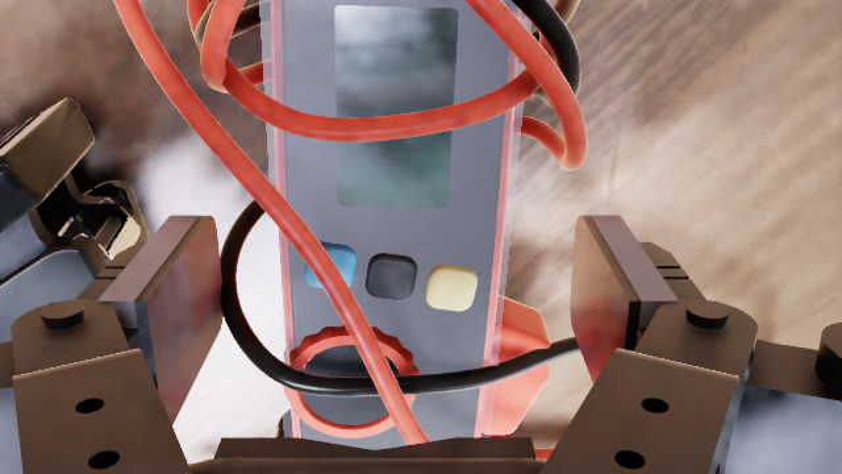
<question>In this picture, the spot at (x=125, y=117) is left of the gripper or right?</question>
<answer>left</answer>
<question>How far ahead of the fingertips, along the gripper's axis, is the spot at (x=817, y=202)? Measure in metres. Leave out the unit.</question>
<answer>0.041</answer>
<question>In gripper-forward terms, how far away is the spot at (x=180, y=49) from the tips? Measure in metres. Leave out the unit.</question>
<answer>0.040</answer>
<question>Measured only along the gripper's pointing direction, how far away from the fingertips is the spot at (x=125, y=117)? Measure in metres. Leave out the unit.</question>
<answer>0.040</answer>
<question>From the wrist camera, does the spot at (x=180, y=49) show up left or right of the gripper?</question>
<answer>left</answer>
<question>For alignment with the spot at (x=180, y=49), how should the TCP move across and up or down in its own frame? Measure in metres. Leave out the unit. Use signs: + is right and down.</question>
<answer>-0.046, -0.032</answer>
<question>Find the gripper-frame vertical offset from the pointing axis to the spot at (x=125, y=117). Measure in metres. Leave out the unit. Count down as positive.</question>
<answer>-0.018</answer>
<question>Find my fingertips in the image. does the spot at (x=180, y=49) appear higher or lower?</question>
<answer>Higher.</answer>
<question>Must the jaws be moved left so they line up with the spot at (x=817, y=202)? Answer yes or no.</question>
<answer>No.</answer>
